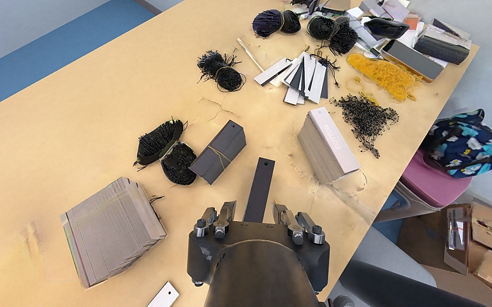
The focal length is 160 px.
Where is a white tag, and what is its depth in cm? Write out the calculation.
Position in the image: (325, 121)
Endpoints: (316, 108), (352, 170)
Size in the image = √((352 − 316)² + (170 − 108)²) = 72 px
Actual size ≈ 12.5 cm
Depth = focal length × actual size ÷ size in the image = 160 × 12.5 ÷ 72 = 27.8 cm
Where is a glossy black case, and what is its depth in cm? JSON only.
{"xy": [378, 25], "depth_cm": 47.5}
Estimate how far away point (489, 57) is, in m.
0.535
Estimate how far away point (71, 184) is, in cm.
37.0
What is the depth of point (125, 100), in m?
0.457
